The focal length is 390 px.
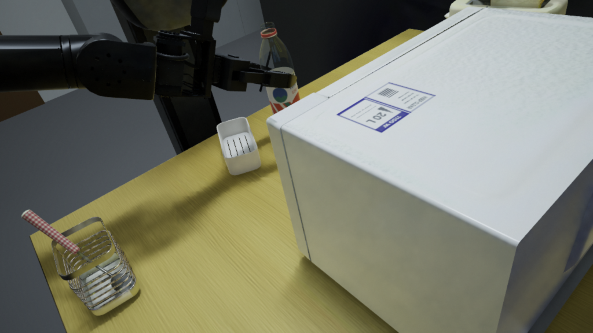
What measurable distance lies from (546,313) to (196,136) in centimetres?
95.6

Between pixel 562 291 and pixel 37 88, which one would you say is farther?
pixel 37 88

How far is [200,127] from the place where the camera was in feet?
3.816

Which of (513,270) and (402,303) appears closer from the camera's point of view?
(513,270)

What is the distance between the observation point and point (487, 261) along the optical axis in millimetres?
294

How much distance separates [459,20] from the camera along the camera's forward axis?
603mm

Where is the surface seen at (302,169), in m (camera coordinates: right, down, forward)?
(0.006, 0.003, 0.454)

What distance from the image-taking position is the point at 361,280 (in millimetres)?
480

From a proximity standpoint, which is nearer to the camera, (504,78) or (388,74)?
(504,78)

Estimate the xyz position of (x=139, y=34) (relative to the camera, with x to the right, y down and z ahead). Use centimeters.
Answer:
(-38.2, -32.3, 95.7)

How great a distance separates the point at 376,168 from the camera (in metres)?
0.354

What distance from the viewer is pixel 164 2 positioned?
29.30 inches

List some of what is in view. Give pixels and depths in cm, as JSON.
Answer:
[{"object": "red checked utensil handle", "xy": [35, 218], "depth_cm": 57.8}, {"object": "white rectangular container", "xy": [239, 163], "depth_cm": 80.3}, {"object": "silver wire basket", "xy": [117, 263], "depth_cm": 66.1}]

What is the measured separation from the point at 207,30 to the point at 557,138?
50.9 cm

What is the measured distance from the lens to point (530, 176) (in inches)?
12.30

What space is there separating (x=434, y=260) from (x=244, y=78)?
460mm

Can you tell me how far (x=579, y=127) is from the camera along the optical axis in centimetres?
35.0

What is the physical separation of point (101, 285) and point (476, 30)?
0.692 metres
